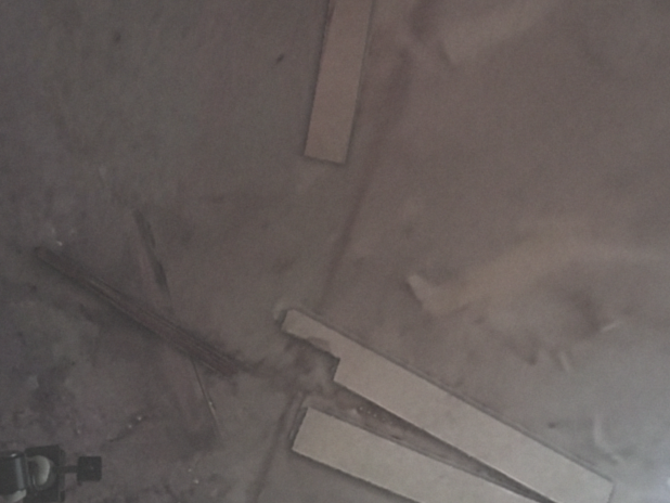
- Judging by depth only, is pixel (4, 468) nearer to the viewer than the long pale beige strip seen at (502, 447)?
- Yes
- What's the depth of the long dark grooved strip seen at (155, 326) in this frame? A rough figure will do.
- Approx. 7 ft
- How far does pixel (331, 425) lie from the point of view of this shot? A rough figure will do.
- Approx. 7 ft
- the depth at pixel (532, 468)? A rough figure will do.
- Approx. 7 ft
